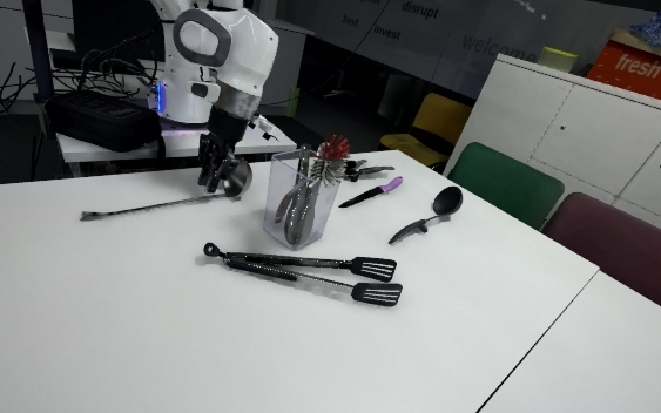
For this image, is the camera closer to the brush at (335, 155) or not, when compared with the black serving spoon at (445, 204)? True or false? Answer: True
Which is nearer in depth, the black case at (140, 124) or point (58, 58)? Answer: The black case at (140, 124)
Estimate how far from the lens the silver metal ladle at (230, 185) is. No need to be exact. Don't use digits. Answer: Seventy-nine centimetres
